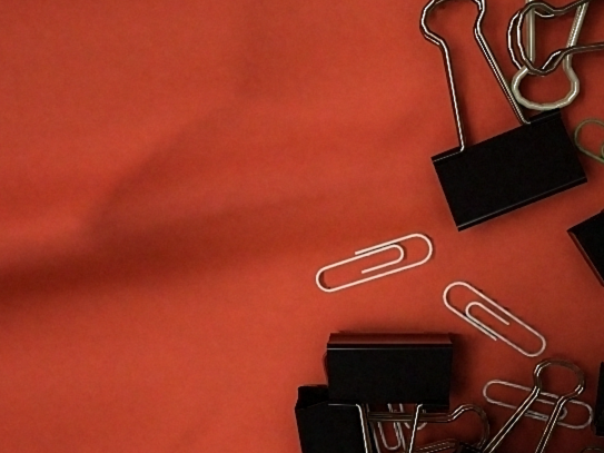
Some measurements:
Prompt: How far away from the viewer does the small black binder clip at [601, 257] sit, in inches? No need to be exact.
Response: 6 inches

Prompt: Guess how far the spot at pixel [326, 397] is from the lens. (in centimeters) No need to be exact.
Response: 17 centimeters

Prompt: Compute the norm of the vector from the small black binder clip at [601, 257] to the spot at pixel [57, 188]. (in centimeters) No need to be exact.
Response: 13 centimeters

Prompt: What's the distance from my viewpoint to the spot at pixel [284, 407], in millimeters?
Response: 180 millimeters

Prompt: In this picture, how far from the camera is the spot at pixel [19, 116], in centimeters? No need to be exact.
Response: 16 centimeters

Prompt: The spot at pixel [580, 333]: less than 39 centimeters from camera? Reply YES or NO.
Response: YES

